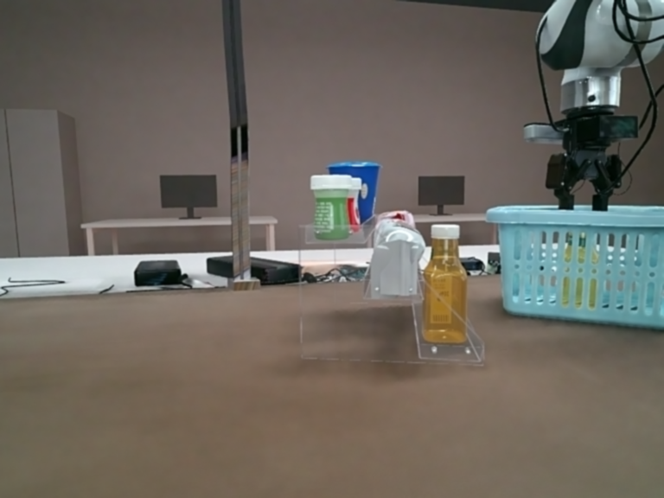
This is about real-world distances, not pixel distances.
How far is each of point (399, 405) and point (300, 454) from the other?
5.05 inches

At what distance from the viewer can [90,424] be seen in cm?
42.8

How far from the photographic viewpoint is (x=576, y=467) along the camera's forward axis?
0.351 meters

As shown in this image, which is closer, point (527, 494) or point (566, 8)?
point (527, 494)

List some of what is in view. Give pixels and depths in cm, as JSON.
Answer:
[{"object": "clear acrylic shelf", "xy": [354, 335], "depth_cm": 57.5}, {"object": "green bottle", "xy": [335, 200], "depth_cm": 58.3}, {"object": "blue basket", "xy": [542, 217], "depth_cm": 71.6}]

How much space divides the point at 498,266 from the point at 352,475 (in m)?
1.010

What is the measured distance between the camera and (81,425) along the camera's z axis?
1.393 feet

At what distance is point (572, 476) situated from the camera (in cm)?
34.0

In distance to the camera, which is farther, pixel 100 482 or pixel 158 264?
pixel 158 264

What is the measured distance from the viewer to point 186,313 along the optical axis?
82.9cm

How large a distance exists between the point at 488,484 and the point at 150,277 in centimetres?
98.1

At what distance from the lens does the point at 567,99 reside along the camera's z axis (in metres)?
0.759

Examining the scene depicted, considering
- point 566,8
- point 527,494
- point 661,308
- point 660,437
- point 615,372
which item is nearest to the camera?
point 527,494

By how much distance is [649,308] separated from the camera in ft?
2.669

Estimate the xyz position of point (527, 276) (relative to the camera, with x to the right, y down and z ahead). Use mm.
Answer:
(406, 56, 925)

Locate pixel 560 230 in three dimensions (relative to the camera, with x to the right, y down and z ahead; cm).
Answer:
(37.1, -3.0, 72.5)

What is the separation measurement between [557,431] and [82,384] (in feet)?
1.664

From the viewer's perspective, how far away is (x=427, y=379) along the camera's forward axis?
1.712ft
